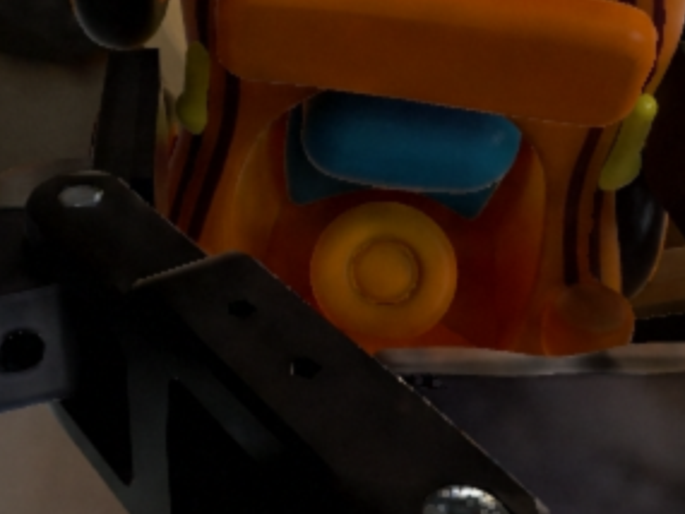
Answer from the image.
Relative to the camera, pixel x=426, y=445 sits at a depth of 3.4 inches.
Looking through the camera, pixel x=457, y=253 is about 7.5 inches away.
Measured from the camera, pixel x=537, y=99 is 5.4 inches away.
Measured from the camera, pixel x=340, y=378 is 3.6 inches away.
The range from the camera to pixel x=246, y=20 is 5.2 inches.
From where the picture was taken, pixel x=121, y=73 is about 5.9 inches away.
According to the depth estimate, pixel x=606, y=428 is 3.9 inches from the camera.
